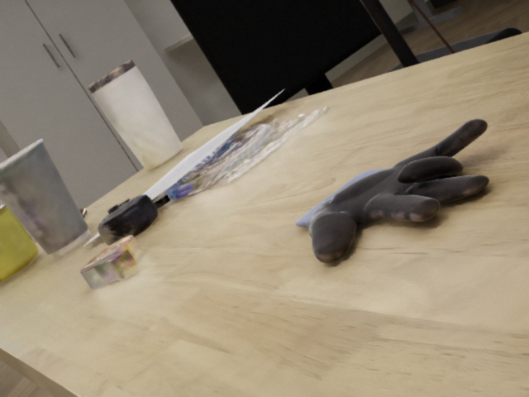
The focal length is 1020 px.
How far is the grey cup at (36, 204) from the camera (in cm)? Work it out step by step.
Actual size ≈ 7.3 cm
Edge pixels: (15, 216), (67, 189)
Size in pixels = √((67 - 15)² + (216 - 189)²) = 59 px
Depth = focal length × actual size / size in pixels = 1020 × 7.3 / 59 = 126.2 cm
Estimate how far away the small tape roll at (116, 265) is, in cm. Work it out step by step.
Actual size ≈ 6.2 cm
Edge pixels: (86, 282), (140, 247)
Size in pixels = √((140 - 86)² + (282 - 247)²) = 64 px
Depth = focal length × actual size / size in pixels = 1020 × 6.2 / 64 = 98.8 cm
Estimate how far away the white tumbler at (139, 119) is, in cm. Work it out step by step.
Actual size ≈ 15.5 cm
Edge pixels: (111, 75), (166, 162)
Size in pixels = √((166 - 111)² + (162 - 75)²) = 103 px
Depth = focal length × actual size / size in pixels = 1020 × 15.5 / 103 = 153.5 cm
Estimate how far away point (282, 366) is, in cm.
52.6
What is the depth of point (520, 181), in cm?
57.4
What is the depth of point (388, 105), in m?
0.983
